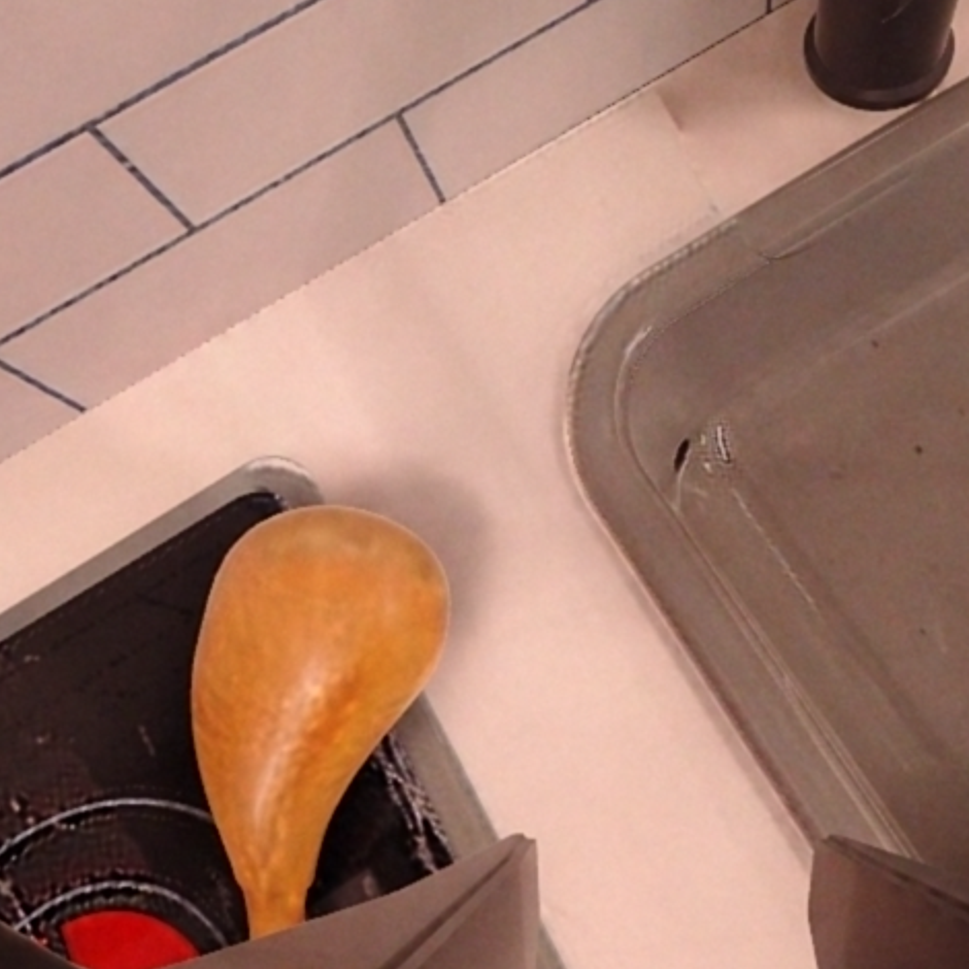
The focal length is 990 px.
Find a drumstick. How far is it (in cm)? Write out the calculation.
Pixel: (320, 636)
Opposite edges: (194, 663), (368, 755)
Apparent size = √((368 - 194)² + (755 - 663)²) = 197 px
Real size ≈ 3.7 cm
Distance from the camera = focal length × real size / apparent size = 990 × 3.7 / 197 = 18.6 cm
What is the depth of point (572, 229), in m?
0.243
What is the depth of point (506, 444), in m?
0.224
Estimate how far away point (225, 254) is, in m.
0.223
